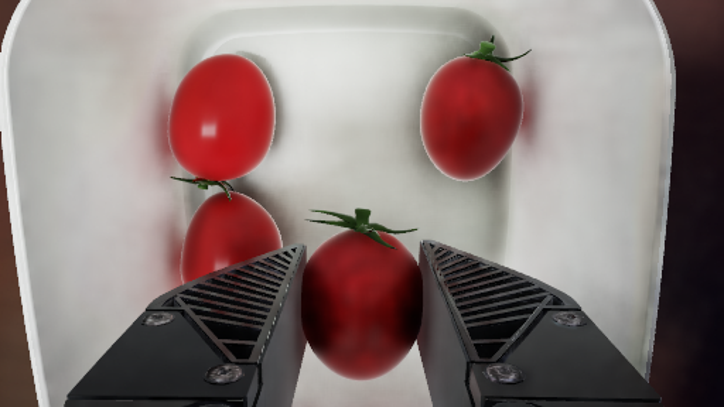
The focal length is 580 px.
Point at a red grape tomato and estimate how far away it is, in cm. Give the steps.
Pixel: (378, 280)
Endpoints: (362, 208), (362, 381)
Span in pixels = 381 - 208 = 173 px
True span ≈ 4.0 cm
Distance = focal length * true span / span in pixels = 580 * 4.0 / 173 = 13.4 cm
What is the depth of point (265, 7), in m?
0.172
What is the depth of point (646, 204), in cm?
10.4
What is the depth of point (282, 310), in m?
0.106
